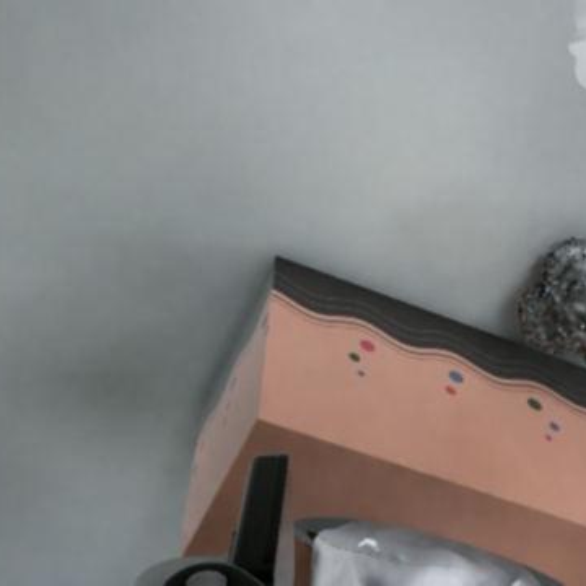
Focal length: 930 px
Operator: From the tips of the fingers, how far forward along the approach axis is pixel column 240, row 186? A rough figure will do.
Robot: 30 cm
Operator: Tell me how far the end effector's fingertips are from pixel column 30, row 248. A rough figure will do.
Robot: 37 cm
Operator: What's the left-right separation from the fingertips to pixel column 240, row 186? A rough figure will do.
Robot: 9 cm to the left
